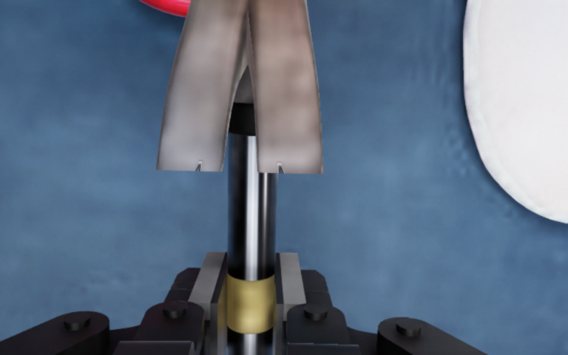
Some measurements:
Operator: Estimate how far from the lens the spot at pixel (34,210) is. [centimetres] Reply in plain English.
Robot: Along the camera's viewing axis, the spot at pixel (34,210) is 22.6 centimetres out.
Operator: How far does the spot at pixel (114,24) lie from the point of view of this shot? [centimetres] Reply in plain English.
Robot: The spot at pixel (114,24) sits 22.0 centimetres from the camera.
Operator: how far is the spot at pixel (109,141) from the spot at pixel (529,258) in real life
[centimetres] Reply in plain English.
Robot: The segment joining the spot at pixel (529,258) and the spot at pixel (109,141) has a length of 17.8 centimetres.
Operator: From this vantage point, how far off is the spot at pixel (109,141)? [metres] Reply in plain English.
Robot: The spot at pixel (109,141) lies at roughly 0.224 metres from the camera.
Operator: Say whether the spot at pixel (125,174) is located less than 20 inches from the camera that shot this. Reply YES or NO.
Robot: YES
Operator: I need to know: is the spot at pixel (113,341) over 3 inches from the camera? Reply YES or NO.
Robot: YES
